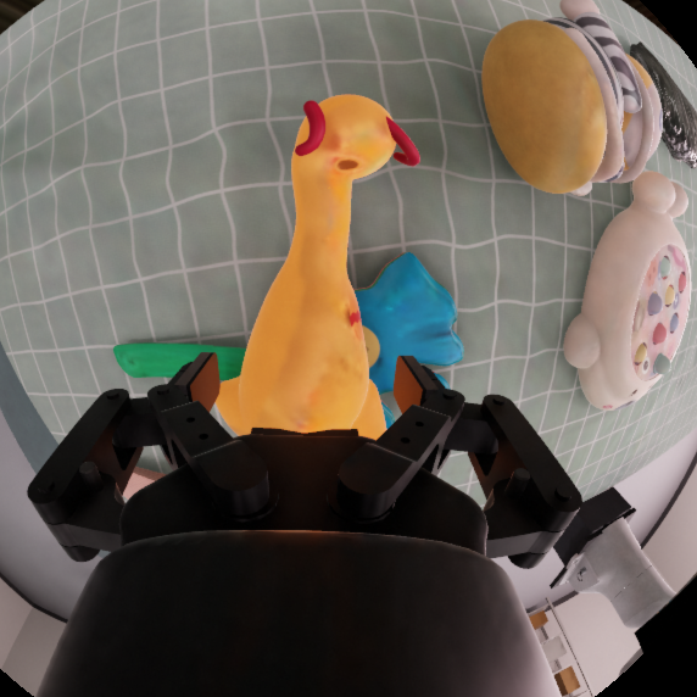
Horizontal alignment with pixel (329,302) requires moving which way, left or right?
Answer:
Right.
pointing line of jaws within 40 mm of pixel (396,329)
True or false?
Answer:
False.
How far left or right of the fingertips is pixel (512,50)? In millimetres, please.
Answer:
116 mm to the right.
